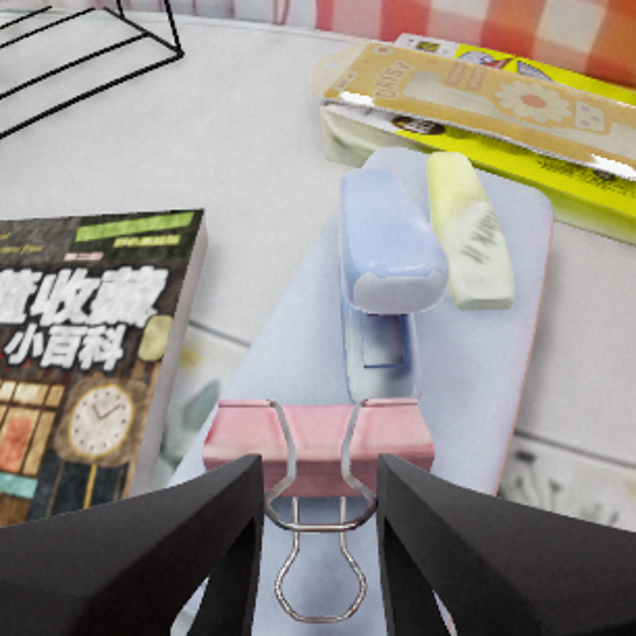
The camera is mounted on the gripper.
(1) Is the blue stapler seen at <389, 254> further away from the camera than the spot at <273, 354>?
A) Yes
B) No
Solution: B
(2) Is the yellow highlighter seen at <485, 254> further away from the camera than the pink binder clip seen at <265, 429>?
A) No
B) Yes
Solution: B
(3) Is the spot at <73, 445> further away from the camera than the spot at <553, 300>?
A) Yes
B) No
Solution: B
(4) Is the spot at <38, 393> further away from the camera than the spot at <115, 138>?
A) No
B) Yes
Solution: A
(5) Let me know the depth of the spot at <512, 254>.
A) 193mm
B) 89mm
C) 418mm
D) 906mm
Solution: A
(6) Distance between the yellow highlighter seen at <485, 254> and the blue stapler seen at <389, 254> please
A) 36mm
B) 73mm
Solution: B
